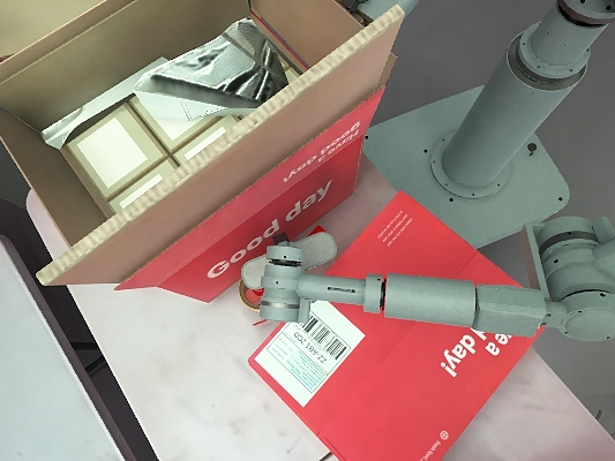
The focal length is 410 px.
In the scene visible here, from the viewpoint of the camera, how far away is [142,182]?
2.107 feet

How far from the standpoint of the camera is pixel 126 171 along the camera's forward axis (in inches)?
25.55

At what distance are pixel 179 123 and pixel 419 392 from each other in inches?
22.73

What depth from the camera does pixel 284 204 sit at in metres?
0.693

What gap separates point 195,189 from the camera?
38.9 cm

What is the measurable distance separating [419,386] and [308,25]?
22.83 inches

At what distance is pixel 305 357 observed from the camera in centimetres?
67.5

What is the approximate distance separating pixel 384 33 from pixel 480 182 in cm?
101.7

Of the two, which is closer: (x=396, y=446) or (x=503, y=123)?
(x=396, y=446)

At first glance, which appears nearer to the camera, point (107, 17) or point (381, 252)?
point (107, 17)

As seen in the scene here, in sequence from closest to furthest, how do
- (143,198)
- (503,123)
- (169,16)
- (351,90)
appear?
(143,198)
(351,90)
(169,16)
(503,123)

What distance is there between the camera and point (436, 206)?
1327 mm

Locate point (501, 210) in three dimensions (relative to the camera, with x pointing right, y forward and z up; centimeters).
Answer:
(60.9, 131.3, 6.3)

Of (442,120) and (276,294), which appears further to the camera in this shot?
(442,120)

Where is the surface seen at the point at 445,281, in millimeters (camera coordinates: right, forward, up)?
(157, 473, -58)

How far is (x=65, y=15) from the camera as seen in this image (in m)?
0.691

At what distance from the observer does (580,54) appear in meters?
0.810

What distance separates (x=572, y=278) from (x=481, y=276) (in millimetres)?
242

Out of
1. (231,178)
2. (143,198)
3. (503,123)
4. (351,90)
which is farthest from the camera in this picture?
(503,123)

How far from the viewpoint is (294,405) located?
655mm

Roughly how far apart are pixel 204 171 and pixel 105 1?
14.84 inches

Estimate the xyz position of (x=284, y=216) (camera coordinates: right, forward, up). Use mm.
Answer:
(-42, 743, 26)

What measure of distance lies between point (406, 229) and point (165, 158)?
425 mm
